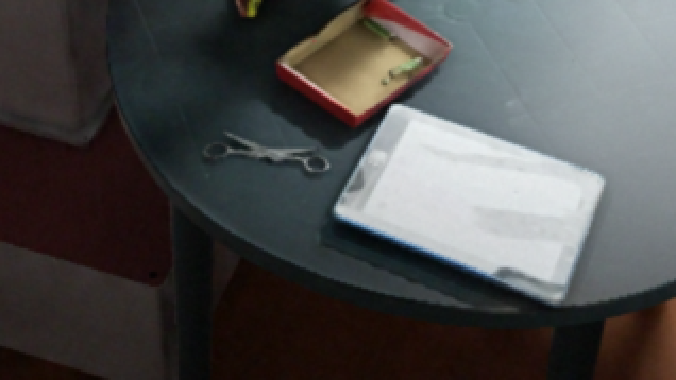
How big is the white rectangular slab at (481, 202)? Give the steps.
True span: about 26.3 cm
Edge pixels: (363, 156), (584, 243)
Span in the image = sqrt((584 - 363)^2 + (243 - 156)^2) = 238 px
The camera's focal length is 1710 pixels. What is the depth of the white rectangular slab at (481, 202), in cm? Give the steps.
Distance from the camera = focal length * true span / span in the image = 1710 * 26.3 / 238 = 189.0 cm
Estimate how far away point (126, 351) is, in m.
2.425
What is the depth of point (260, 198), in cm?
188.2
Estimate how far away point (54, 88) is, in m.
2.433
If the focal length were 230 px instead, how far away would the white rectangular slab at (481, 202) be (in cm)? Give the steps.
Distance from the camera = focal length * true span / span in the image = 230 * 26.3 / 238 = 25.4 cm
